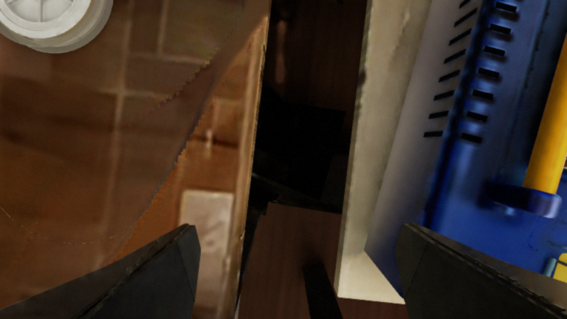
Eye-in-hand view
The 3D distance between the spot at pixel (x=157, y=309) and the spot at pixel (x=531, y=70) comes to 15.6 cm.
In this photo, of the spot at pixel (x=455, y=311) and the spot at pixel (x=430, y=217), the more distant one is the spot at pixel (x=430, y=217).
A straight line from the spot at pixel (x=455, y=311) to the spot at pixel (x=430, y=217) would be 9.3 cm long.
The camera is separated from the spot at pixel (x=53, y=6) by 18.1 cm.
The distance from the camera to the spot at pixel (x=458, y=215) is 16.7 cm.
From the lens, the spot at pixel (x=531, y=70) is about 16.6 cm away.
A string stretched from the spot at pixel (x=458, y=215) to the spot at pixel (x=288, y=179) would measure 54.4 cm.
